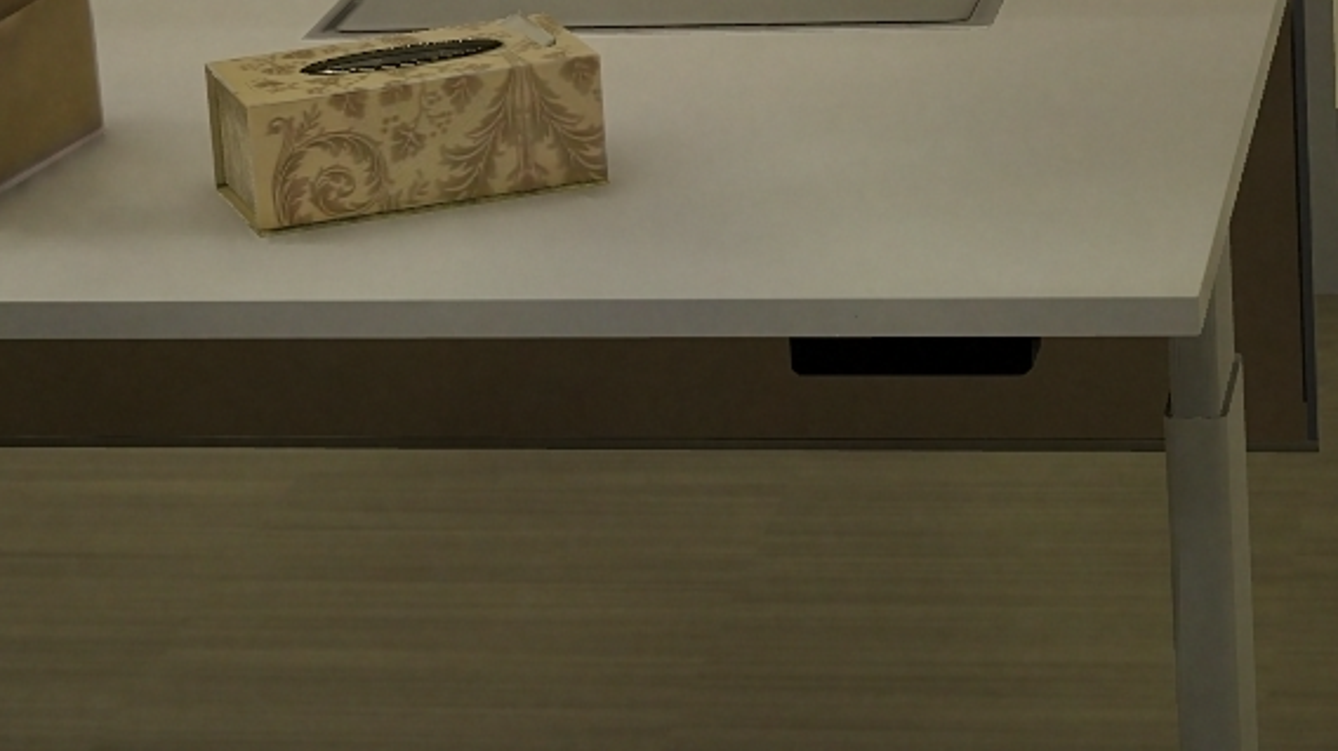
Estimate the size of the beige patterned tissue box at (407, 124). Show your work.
Real span ≈ 26.1 cm
Edge pixels: (212, 153), (602, 96)
Span in the image = sqrt((602 - 212)^2 + (153 - 96)^2) = 394 px
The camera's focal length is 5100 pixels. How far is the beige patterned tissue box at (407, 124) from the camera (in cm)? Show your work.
Depth = focal length * real span / span in the image = 5100 * 26.1 / 394 = 337.8 cm
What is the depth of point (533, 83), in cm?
324.6
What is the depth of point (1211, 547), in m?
3.53
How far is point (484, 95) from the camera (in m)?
3.24
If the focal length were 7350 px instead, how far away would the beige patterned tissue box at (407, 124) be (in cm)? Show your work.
Depth = focal length * real span / span in the image = 7350 * 26.1 / 394 = 486.9 cm
